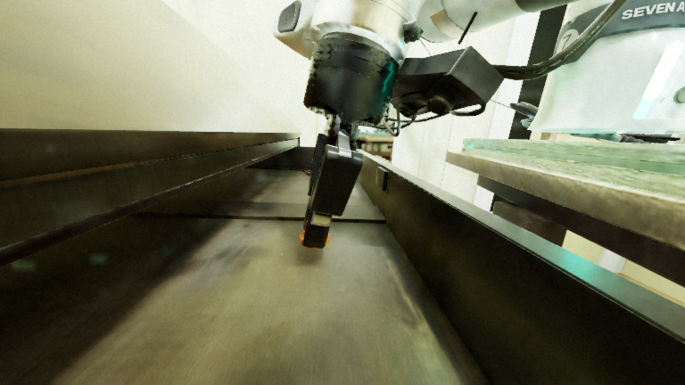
camera distance difference pixel (145, 169) vs pixel (666, 324): 7 cm
line length pixel (419, 372) to pixel (468, 376): 3 cm
depth to pixel (112, 88): 12 cm
pixel (419, 372) vs pixel (210, 17) farther: pixel (210, 17)
farther one between pixel (453, 125) and pixel (468, 376): pixel (453, 125)
